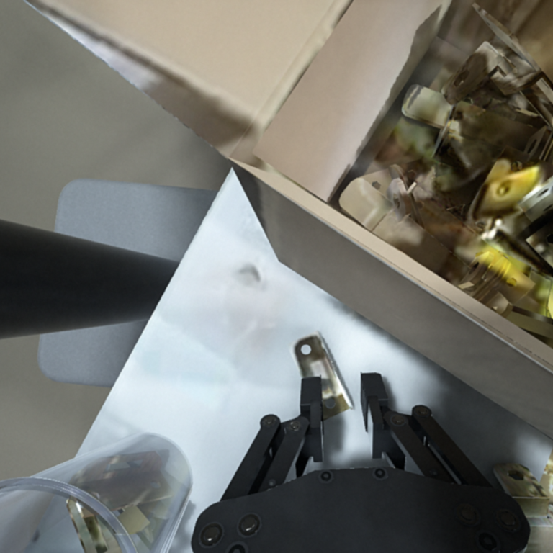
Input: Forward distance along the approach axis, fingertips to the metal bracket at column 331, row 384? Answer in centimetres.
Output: around 0.7 cm
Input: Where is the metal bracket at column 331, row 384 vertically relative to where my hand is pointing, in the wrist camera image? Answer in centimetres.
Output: down 0.7 cm
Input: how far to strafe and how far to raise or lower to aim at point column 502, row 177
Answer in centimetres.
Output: right 6.9 cm, then up 8.6 cm
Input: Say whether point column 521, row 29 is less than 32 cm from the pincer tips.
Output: yes
